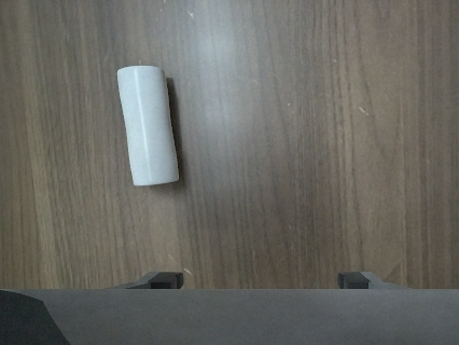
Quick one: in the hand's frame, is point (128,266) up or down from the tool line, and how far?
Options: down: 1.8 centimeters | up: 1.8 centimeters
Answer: down: 1.8 centimeters
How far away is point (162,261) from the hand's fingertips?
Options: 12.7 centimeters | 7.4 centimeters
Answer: 12.7 centimeters
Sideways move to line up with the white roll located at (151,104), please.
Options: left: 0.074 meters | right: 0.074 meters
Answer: left: 0.074 meters
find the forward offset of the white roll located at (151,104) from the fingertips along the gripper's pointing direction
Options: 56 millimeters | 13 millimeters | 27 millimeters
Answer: 56 millimeters
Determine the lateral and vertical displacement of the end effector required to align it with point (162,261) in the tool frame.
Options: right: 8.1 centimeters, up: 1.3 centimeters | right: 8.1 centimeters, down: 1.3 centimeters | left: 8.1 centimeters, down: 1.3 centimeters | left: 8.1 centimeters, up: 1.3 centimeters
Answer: left: 8.1 centimeters, down: 1.3 centimeters
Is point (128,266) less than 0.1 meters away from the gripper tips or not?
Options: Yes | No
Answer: No
